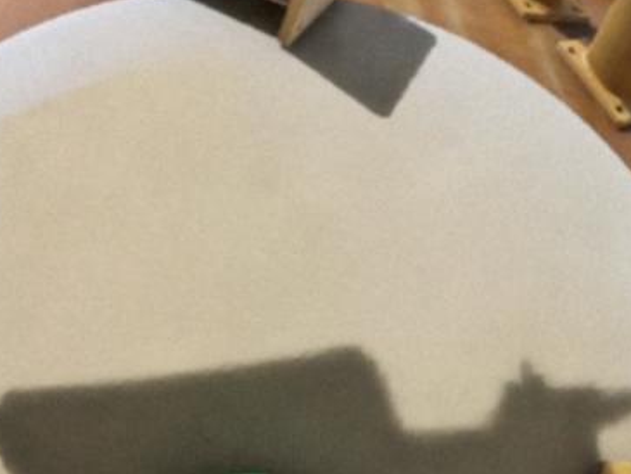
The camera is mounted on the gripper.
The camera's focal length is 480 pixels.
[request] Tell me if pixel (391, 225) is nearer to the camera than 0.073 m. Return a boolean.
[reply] False
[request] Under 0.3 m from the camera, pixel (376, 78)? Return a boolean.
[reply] True
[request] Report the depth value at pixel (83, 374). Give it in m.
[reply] Approximately 0.127 m
